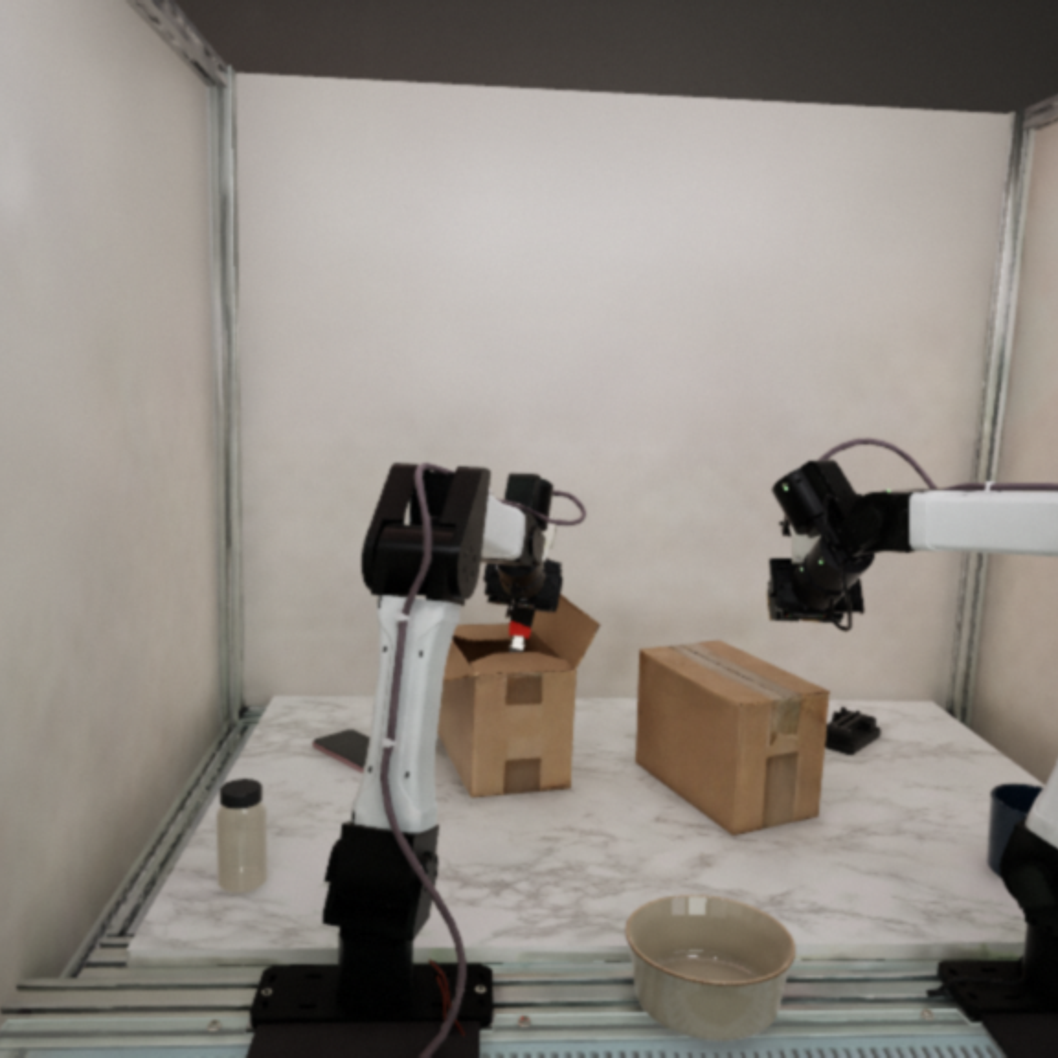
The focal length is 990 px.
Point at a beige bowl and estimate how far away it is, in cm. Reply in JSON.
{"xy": [720, 946], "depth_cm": 92.1}
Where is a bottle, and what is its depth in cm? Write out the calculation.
Location: (234, 864)
Edges: (242, 808), (242, 892)
Size in pixels = 892 − 808 = 84 px
Real size ≈ 8.9 cm
Depth = focal length × real size ÷ size in pixels = 990 × 8.9 ÷ 84 = 104.9 cm
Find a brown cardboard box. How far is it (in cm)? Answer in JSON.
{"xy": [765, 754], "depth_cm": 117.7}
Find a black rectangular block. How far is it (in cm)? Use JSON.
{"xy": [855, 733], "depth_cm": 149.4}
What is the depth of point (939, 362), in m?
1.59
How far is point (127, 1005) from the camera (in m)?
0.84
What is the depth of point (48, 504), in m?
0.91
